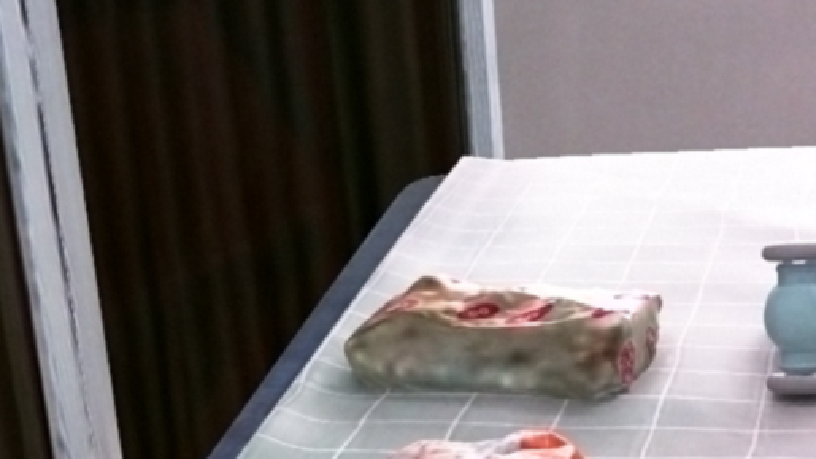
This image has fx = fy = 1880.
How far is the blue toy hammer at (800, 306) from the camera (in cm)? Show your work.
Actual size ≈ 7.2 cm
Opposite edges: (799, 240), (803, 393)
Size in pixels = √((803 - 799)² + (393 - 240)²) = 153 px
Depth = focal length × actual size / size in pixels = 1880 × 7.2 / 153 = 88.5 cm
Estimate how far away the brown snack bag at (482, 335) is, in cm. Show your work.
Actual size ≈ 15.0 cm
Opposite edges: (360, 326), (655, 350)
Size in pixels = √((655 - 360)² + (350 - 326)²) = 296 px
Depth = focal length × actual size / size in pixels = 1880 × 15.0 / 296 = 95.3 cm
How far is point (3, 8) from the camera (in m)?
0.949
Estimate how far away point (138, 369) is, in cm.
156.1
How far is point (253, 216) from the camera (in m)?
1.533
